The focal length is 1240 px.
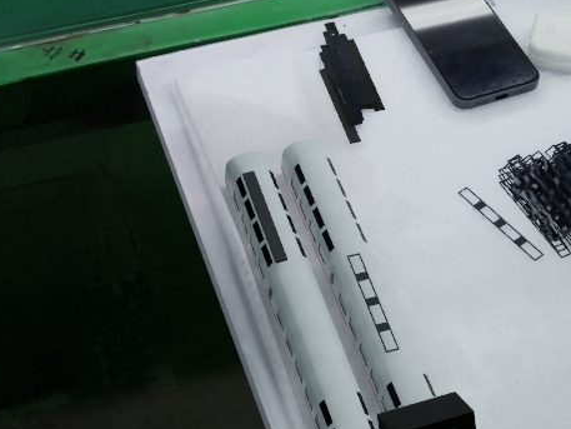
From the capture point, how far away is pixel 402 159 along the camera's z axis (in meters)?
0.99

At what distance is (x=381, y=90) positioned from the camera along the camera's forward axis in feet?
3.40

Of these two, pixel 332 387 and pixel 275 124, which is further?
pixel 275 124

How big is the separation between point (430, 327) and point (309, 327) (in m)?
0.10

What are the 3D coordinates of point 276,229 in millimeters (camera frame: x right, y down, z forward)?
(-6, 11, 893)

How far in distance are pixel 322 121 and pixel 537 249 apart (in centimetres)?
20.5

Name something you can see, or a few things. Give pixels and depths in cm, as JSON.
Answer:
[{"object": "dark flat strip", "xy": [351, 138], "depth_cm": 99.9}, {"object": "white train car shell", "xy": [405, 367], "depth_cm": 82.2}, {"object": "black window strip", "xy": [372, 302], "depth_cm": 85.4}, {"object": "black smartphone", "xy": [475, 61], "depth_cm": 104.0}]

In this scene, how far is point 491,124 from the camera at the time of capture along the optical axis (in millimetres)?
1012

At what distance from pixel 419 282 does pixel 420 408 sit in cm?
30.9

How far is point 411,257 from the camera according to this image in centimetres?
92.8

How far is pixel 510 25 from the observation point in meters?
1.09

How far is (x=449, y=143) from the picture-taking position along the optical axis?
99.9 cm

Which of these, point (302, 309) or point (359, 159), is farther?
point (359, 159)

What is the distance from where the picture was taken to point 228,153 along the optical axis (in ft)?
3.25

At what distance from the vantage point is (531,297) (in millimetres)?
906

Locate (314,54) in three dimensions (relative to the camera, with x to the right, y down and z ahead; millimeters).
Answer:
(24, -136, 1061)

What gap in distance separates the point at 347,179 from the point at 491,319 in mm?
164

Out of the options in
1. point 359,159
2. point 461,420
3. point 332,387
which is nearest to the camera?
point 461,420
